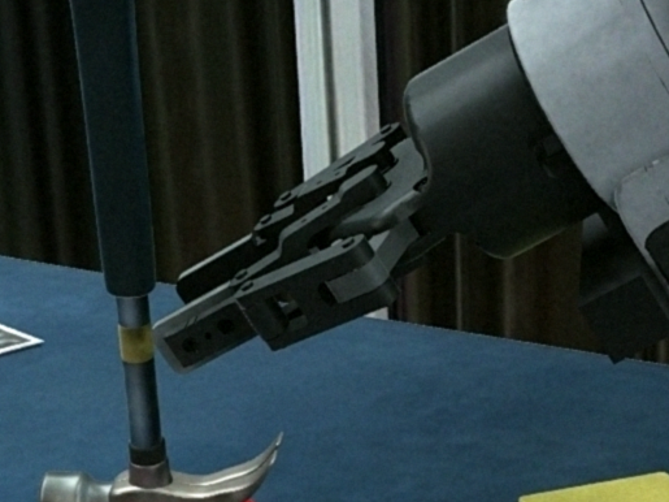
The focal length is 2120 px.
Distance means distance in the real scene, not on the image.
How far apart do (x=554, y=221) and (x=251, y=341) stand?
16.20 inches

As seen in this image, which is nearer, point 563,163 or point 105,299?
point 563,163

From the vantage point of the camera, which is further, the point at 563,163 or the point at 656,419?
the point at 656,419

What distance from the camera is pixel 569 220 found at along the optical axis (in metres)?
0.757

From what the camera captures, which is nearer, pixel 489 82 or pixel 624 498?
pixel 489 82

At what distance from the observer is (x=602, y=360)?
1.088 meters

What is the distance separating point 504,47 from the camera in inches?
29.33

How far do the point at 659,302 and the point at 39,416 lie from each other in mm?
396

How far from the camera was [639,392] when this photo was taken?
3.409ft

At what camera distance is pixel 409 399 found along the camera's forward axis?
104.1 centimetres

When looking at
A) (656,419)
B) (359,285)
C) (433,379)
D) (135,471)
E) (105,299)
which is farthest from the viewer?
(105,299)

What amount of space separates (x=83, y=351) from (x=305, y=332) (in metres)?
0.406

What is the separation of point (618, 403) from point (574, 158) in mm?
321

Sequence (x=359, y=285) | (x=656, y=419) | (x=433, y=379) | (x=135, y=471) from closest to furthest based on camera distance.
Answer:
1. (x=359, y=285)
2. (x=135, y=471)
3. (x=656, y=419)
4. (x=433, y=379)

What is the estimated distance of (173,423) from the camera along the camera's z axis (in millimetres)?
1021

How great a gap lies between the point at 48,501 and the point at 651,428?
30.0cm

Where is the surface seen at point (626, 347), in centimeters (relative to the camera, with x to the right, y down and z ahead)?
(10.3, 3.4, 74.8)

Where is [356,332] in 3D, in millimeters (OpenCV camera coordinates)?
(12, 44, 1151)

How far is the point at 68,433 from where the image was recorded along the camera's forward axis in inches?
39.85

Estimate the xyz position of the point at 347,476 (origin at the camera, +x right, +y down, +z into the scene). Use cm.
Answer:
(0.6, 10.0, 94.5)

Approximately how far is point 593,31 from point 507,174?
58mm

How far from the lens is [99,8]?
762mm

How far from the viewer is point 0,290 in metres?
1.257
